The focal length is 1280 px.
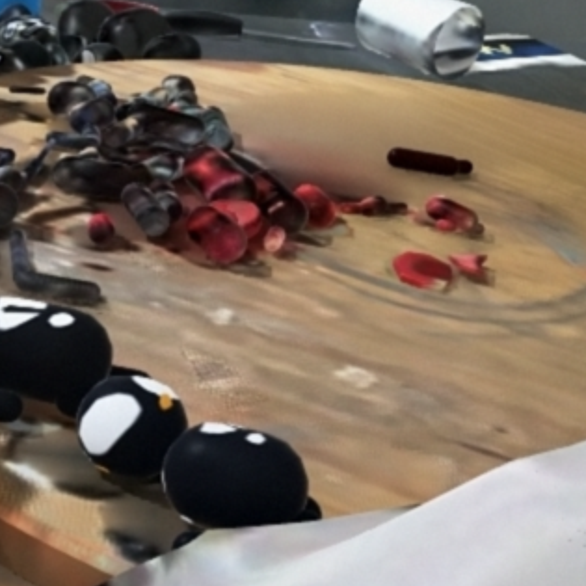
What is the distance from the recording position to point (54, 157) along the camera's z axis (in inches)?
15.91

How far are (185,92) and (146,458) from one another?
0.773ft

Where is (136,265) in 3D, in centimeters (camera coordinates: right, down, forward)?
(-4.2, -0.7, 34.4)

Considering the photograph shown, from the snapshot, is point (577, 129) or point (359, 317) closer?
point (359, 317)

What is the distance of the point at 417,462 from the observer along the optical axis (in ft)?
0.926

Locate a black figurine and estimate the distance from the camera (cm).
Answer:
[56,359], 26.6 cm

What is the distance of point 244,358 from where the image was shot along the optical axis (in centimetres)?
30.9

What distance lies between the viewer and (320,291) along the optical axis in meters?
0.349

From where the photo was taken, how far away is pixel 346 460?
0.912ft

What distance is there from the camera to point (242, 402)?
29.1 centimetres

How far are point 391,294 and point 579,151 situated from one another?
0.565ft

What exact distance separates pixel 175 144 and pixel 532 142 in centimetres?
14.7

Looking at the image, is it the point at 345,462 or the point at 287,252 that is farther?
the point at 287,252

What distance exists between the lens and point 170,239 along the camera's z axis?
1.190 feet

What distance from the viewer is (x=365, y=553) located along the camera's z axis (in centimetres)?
20.7

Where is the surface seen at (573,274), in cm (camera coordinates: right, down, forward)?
(8.2, -0.6, 38.8)

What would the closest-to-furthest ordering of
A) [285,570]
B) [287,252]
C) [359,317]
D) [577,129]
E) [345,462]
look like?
[285,570] → [345,462] → [359,317] → [287,252] → [577,129]

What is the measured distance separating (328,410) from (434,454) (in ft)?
0.084

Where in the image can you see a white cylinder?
[408,21]
